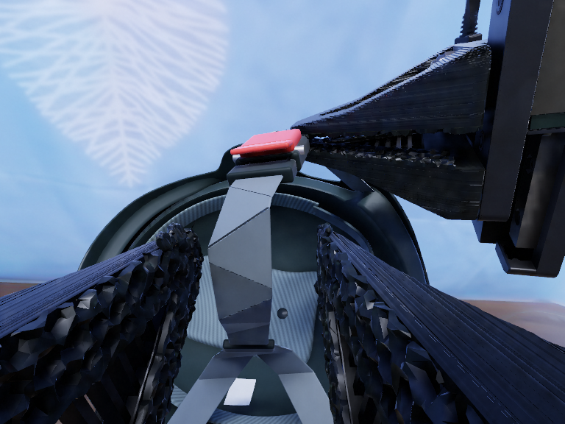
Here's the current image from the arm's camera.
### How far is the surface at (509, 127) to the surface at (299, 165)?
2.5 in.

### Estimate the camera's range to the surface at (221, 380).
6.3 in.

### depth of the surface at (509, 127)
3.1 in.

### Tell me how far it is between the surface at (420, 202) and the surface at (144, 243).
9.2 in.

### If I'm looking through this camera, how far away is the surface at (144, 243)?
9.9 in.

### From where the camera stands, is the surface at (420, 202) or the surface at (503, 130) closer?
The surface at (503, 130).

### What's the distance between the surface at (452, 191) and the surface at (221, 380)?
6.0 in.

